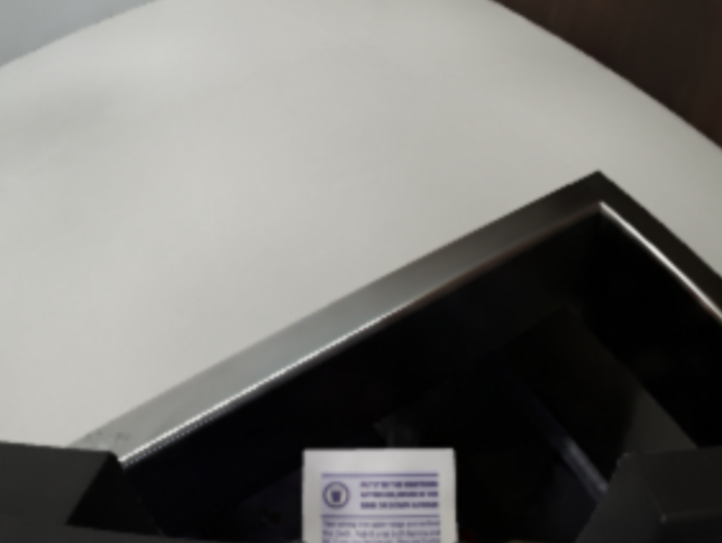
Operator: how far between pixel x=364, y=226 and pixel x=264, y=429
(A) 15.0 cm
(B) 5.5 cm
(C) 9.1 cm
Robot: C
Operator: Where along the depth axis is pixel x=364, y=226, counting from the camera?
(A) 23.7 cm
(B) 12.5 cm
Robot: A
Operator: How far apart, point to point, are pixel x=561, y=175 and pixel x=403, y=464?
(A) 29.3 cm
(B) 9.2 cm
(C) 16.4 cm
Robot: C
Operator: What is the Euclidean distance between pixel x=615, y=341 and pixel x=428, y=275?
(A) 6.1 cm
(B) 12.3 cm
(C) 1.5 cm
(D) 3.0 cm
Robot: B
